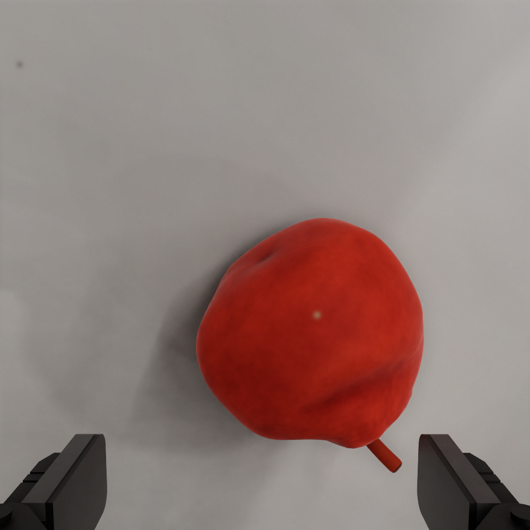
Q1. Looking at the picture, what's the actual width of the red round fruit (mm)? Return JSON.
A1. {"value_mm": 79}

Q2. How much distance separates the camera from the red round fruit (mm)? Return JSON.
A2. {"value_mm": 167}

